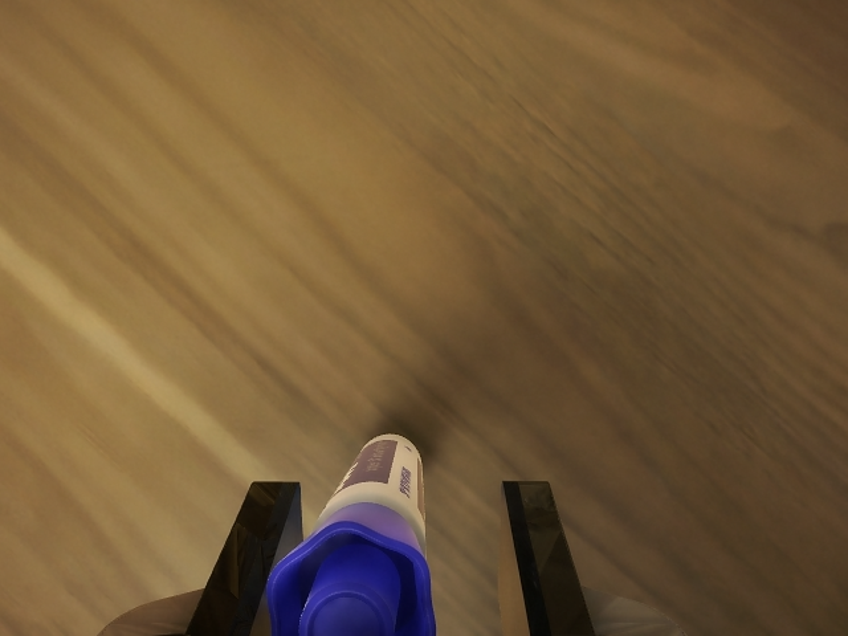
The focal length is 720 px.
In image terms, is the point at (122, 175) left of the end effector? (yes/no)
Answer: yes
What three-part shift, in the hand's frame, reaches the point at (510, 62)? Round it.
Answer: right by 3 cm, up by 8 cm and forward by 11 cm
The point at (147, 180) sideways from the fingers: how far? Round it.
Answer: left by 7 cm
